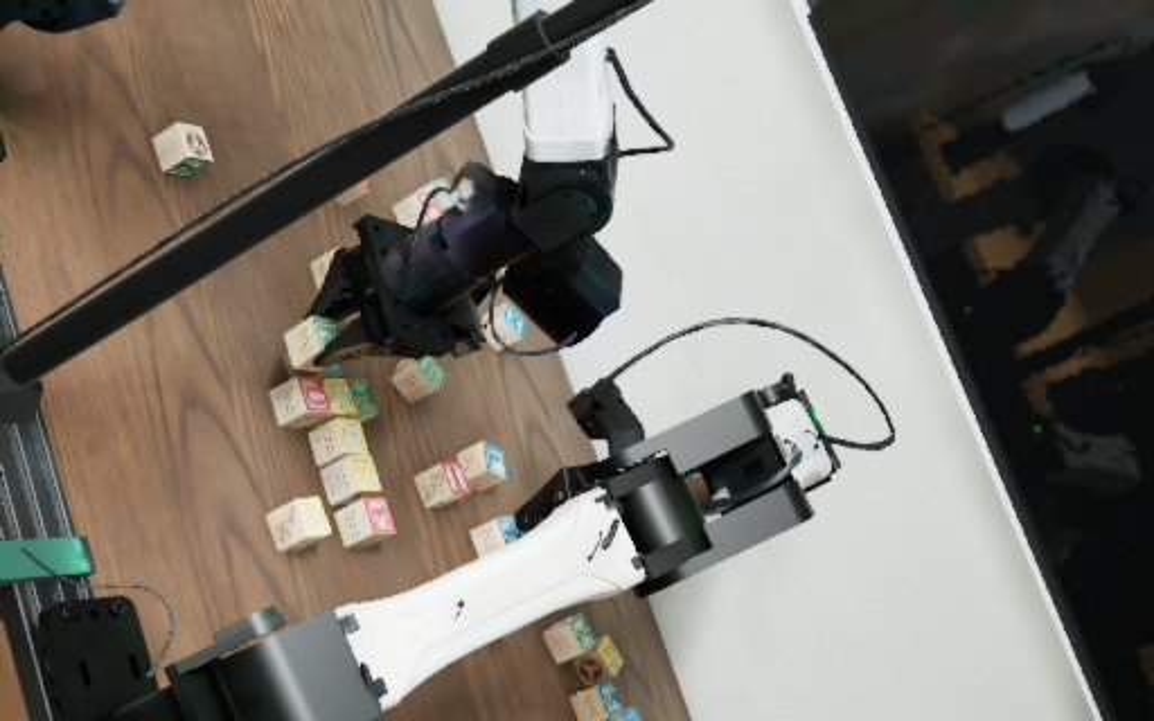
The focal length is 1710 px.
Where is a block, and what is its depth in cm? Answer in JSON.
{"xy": [291, 530], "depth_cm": 125.0}
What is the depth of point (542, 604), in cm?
102.4
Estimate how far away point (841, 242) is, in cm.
161.7
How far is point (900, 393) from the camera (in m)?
1.58
